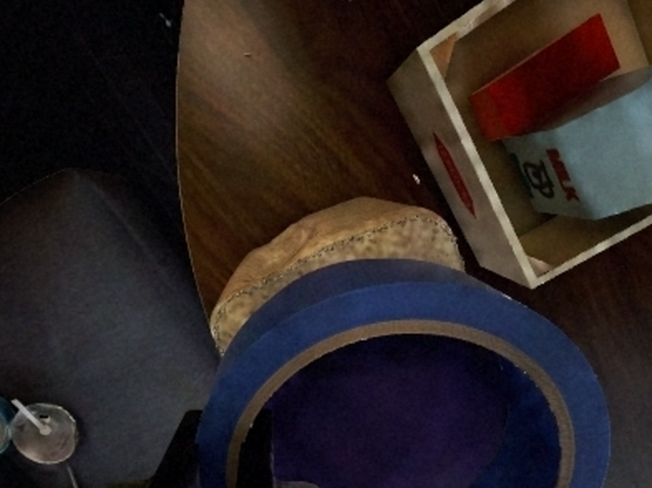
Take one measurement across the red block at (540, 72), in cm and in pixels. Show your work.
Physical span: about 3.0 cm
Edges: (529, 55), (561, 104)
Span in the image = sqrt((561 - 529)^2 + (104 - 55)^2) = 59 px
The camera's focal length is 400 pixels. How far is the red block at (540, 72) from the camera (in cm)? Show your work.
Depth = focal length * physical span / span in the image = 400 * 3.0 / 59 = 20.3 cm
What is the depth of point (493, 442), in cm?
12.9
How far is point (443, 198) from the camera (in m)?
0.255
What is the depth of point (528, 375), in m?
0.087
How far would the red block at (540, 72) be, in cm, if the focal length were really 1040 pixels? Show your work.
Depth = focal length * physical span / span in the image = 1040 * 3.0 / 59 = 52.9 cm
